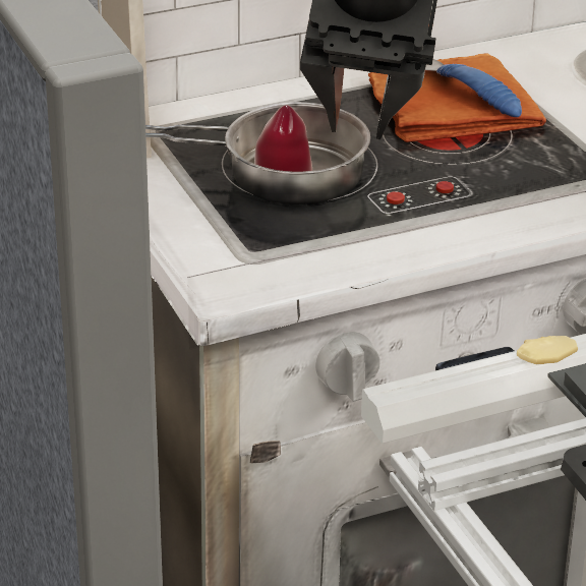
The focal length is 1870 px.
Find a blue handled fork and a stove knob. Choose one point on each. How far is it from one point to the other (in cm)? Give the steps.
Blue handled fork: pixel (500, 100), depth ≈ 132.4 cm
Stove knob: pixel (338, 361), depth ≈ 118.9 cm
Gap in the image plane ≈ 21.9 cm
Depth gap = 132.4 - 118.9 = 13.5 cm
Straight-line distance = √(gap in the image plane² + depth gap²) = √(21.9² + 13.5²) = 25.7 cm
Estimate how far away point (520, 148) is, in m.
1.305
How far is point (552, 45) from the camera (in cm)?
145.0
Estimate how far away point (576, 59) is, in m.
1.418
